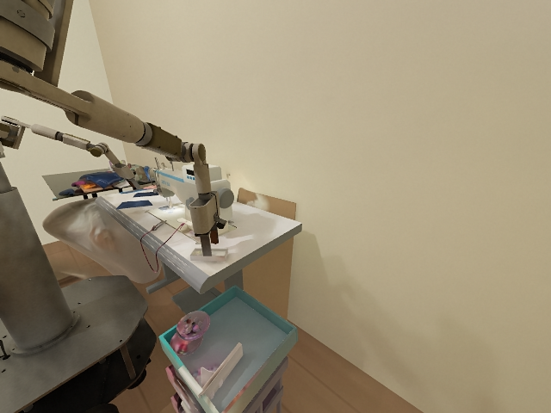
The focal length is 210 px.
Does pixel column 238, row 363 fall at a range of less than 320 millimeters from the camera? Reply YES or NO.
NO

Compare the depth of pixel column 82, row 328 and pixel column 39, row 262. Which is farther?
pixel column 82, row 328

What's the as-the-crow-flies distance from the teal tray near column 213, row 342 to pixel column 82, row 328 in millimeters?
611 millimeters

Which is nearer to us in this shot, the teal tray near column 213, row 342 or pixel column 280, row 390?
the teal tray near column 213, row 342

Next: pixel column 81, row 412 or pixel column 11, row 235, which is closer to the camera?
pixel column 11, row 235

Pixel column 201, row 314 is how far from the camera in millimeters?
712 millimeters

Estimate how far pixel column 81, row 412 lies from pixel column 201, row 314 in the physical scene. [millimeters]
589 millimeters

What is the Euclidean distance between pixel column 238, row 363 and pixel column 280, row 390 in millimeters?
335 millimeters

